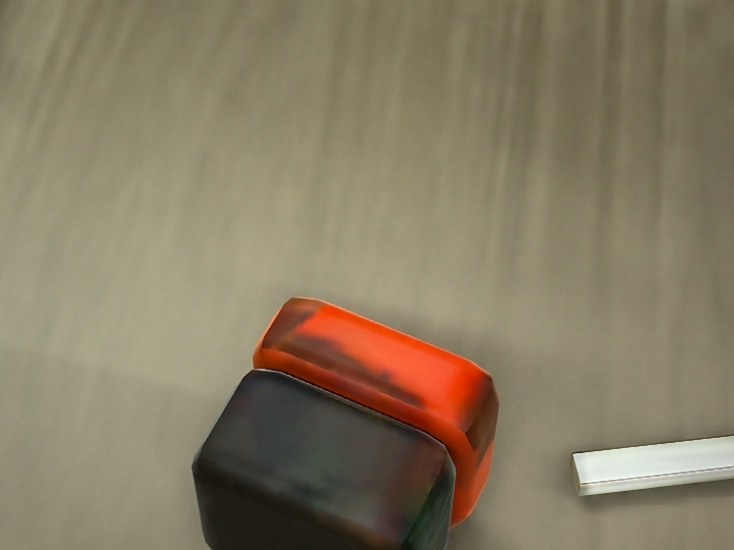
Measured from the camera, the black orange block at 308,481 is 0.308 m away.
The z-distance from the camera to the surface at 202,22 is 0.449 m.
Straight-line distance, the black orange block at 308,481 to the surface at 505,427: 0.082 m.
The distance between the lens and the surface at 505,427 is 0.378 m.
